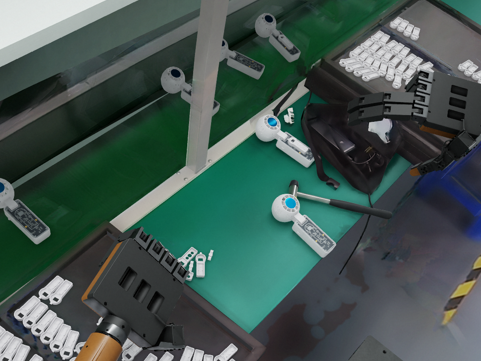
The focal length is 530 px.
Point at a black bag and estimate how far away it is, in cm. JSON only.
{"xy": [370, 143], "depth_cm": 132.3}
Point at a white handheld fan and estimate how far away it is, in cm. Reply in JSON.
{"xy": [286, 213], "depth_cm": 118.7}
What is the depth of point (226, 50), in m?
1.474
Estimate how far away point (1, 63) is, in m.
0.575
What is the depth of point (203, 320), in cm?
106.1
